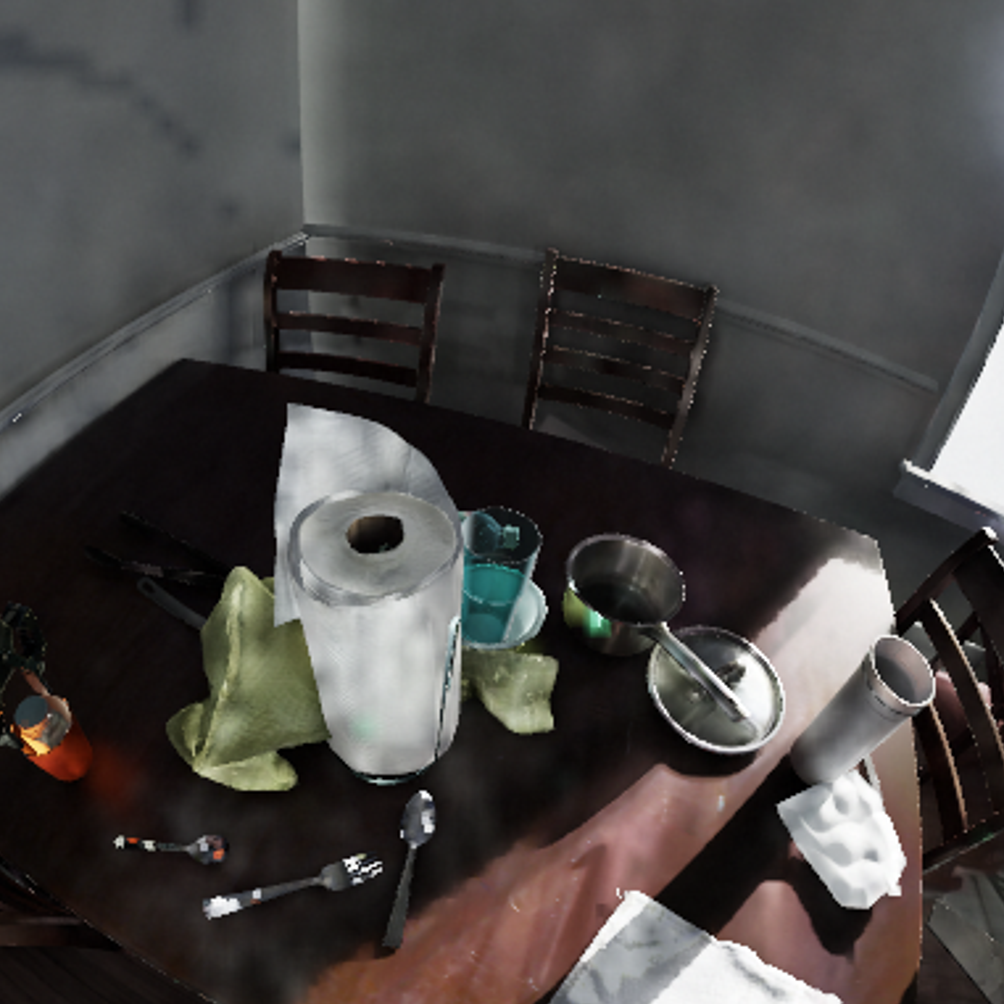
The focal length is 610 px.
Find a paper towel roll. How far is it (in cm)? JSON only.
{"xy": [380, 641], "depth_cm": 44.0}
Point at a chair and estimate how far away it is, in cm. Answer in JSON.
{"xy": [333, 280], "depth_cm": 124.6}
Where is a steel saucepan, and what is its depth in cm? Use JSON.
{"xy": [623, 573], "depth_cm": 80.8}
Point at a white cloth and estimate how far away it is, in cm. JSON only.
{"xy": [873, 855], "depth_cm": 53.2}
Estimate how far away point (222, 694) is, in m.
0.596
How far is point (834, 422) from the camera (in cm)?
133.5
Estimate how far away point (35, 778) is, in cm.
57.7
